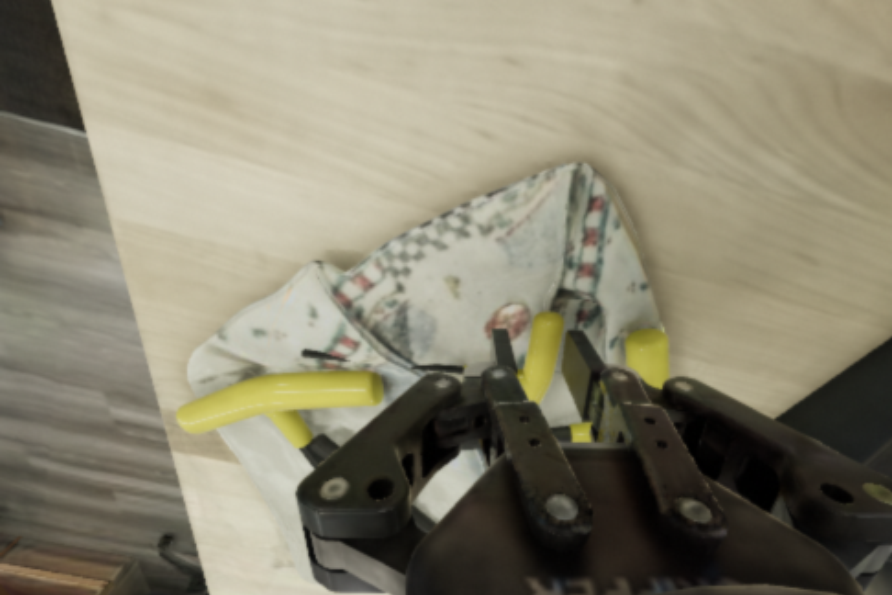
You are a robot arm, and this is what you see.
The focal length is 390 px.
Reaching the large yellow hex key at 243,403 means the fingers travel 6.0 inches to the left, 1.7 inches down and 0.8 inches forward.
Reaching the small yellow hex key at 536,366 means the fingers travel 0.2 inches to the right, 0.6 inches down and 0.4 inches forward.
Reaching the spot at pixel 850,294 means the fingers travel 5.9 inches to the right, 0.8 inches up and 0.6 inches forward.
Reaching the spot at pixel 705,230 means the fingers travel 2.9 inches to the right, 1.9 inches up and 0.7 inches forward.
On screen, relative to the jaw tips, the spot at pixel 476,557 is lower.
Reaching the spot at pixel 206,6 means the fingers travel 4.8 inches to the left, 5.0 inches up and 0.8 inches forward.
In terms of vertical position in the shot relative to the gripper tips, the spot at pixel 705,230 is further up.
